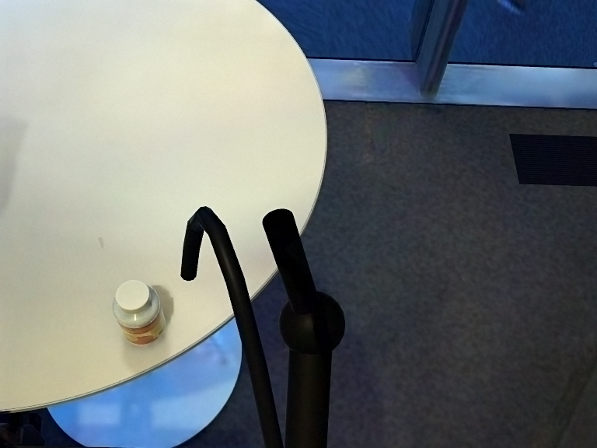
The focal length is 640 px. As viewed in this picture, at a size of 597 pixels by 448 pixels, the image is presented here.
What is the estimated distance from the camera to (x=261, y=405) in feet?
0.640

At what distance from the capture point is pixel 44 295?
83.9cm

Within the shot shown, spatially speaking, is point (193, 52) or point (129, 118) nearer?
point (129, 118)

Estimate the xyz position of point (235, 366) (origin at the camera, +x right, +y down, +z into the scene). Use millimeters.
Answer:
(-186, 423, 1884)

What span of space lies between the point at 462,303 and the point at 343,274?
390 millimetres

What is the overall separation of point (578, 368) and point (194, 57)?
1521mm

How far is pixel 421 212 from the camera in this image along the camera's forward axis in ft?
7.213

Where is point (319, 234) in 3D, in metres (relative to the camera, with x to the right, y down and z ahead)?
(0.072, 0.035, 2.137)

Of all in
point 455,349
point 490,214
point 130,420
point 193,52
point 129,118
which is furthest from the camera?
point 490,214

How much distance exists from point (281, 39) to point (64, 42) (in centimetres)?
37.3

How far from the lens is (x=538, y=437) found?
182.7 cm

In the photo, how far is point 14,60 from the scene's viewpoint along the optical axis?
106.0cm

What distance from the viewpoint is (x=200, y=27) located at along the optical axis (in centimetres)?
112.9

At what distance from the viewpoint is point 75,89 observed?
1.034 metres

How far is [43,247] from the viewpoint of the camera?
2.877 feet

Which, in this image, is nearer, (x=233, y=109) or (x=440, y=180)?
(x=233, y=109)

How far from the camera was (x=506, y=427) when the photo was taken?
1838 mm

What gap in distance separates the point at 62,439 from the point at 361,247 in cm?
107.0

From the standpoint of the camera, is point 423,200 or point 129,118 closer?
point 129,118

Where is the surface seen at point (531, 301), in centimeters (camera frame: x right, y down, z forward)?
(75.0, 24.9, 204.5)

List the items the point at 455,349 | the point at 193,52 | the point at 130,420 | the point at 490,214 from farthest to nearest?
1. the point at 490,214
2. the point at 455,349
3. the point at 130,420
4. the point at 193,52

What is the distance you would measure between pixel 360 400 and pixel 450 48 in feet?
4.091

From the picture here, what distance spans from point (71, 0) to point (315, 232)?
3.873 ft
